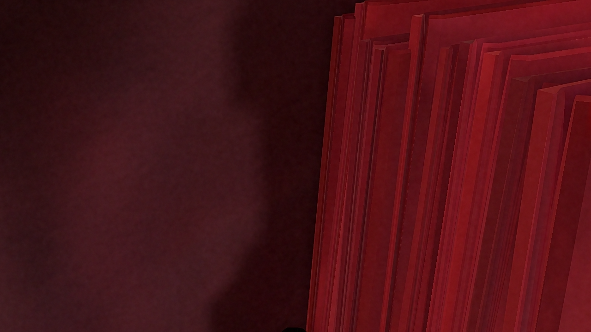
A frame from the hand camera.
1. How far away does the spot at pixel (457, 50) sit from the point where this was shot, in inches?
approx. 2.6 inches
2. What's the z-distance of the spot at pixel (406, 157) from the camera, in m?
approx. 0.077 metres
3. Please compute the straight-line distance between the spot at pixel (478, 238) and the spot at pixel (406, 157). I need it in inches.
approx. 0.8 inches
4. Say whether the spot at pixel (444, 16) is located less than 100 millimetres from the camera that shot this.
yes
